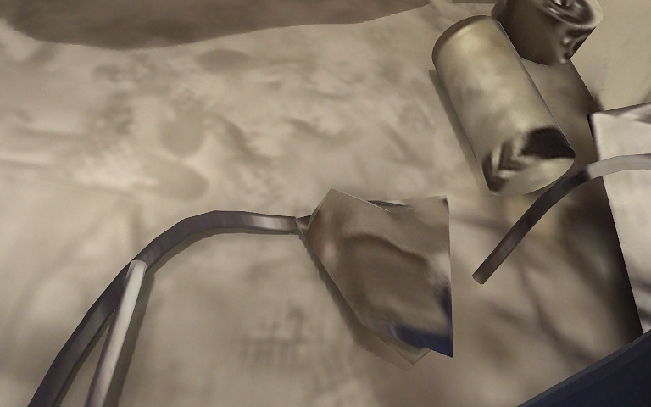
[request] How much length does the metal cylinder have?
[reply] 75 millimeters.
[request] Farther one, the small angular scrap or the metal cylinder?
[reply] The metal cylinder.
